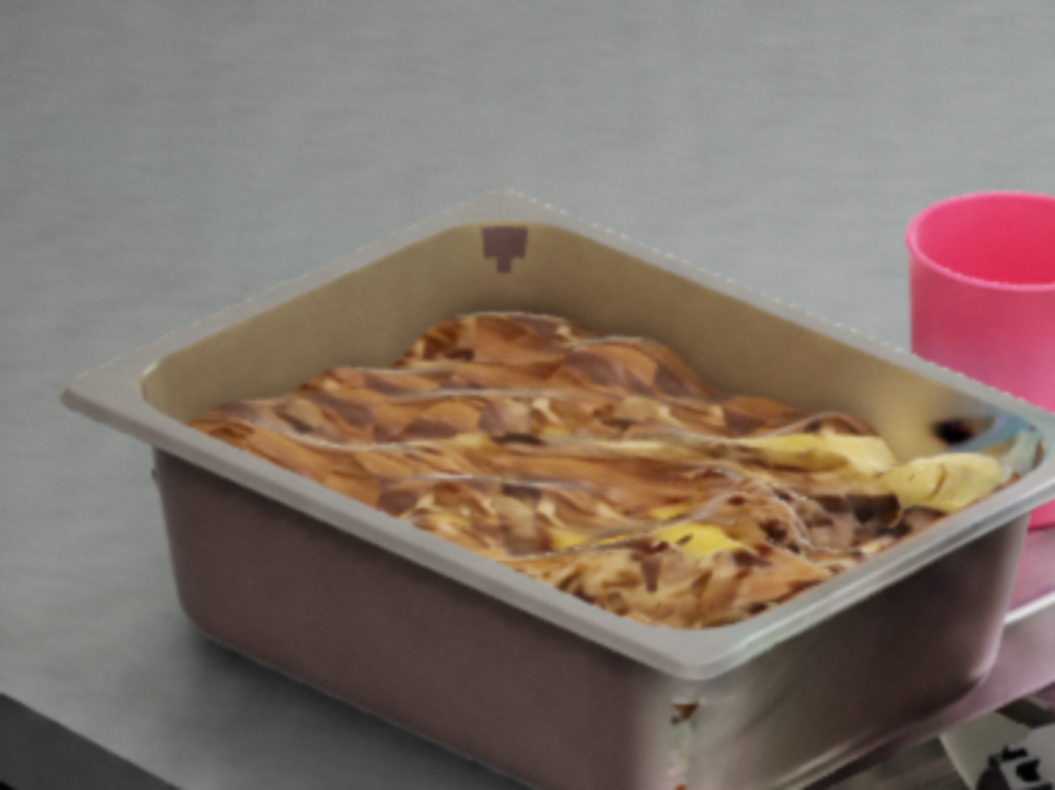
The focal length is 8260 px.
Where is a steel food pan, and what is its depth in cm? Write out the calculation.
Location: (898, 653)
Edge pixels: (154, 340), (982, 679)
Apparent span = √((982 - 154)² + (679 - 340)²) = 895 px
Actual span ≈ 34.4 cm
Distance = focal length × actual span / apparent span = 8260 × 34.4 / 895 = 317.5 cm
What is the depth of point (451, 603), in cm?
305.2
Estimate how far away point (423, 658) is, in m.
3.079
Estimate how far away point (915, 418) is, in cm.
318.6
